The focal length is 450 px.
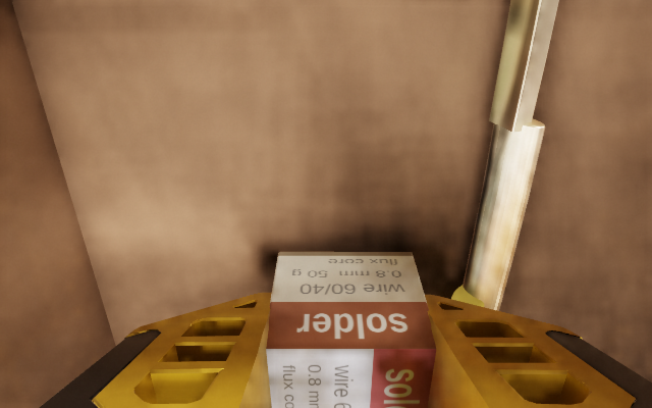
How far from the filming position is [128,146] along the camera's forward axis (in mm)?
117

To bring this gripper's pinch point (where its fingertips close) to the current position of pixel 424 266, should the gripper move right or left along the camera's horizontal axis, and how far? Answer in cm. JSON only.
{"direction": "right", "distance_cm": 2.5}

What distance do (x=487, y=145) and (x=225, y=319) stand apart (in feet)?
0.26

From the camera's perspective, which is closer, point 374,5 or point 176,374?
point 176,374

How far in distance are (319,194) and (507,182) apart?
0.160ft

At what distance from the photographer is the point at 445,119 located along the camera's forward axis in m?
0.11

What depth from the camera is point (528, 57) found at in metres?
0.10

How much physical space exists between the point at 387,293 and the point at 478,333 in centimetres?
2.1

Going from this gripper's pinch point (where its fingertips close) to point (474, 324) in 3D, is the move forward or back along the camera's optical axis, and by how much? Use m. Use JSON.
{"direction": "back", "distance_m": 0.025}

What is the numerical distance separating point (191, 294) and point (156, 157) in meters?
0.05

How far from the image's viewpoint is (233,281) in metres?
0.14

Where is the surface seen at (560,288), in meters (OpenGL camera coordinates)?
(0.074, -0.026, -0.141)

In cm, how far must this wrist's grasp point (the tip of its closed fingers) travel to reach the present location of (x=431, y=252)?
3.5

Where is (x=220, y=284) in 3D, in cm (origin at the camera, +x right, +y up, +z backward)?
(-3.3, -2.5, -13.9)

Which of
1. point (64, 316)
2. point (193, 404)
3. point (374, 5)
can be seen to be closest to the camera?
point (193, 404)

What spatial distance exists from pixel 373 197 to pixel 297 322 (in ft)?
0.15

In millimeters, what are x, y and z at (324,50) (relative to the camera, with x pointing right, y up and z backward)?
(0, 36, -106)

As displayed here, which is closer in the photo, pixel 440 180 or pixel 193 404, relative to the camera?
pixel 193 404

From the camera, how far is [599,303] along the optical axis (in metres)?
0.14

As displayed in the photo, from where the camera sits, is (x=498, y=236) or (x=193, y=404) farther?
(x=498, y=236)

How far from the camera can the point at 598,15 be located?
0.336ft

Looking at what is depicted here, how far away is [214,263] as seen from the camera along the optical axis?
0.14 metres

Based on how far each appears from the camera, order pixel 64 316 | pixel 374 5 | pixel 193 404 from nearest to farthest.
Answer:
pixel 193 404 → pixel 374 5 → pixel 64 316

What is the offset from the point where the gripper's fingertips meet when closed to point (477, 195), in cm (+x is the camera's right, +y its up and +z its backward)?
(3.7, 3.2, -0.8)

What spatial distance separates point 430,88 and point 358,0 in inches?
1.06

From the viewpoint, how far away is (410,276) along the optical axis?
108mm

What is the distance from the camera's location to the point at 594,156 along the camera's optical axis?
0.391ft
